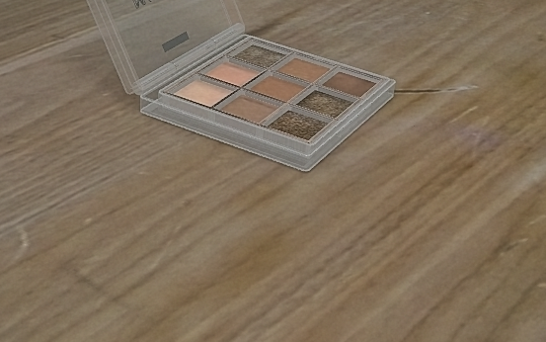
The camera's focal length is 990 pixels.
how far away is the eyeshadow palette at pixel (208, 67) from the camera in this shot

14.0 inches

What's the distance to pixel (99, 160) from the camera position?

12.3 inches

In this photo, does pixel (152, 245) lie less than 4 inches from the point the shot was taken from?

no

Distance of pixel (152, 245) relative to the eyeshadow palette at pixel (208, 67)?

3.9 inches

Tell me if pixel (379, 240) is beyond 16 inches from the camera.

no

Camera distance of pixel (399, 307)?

10.2 inches

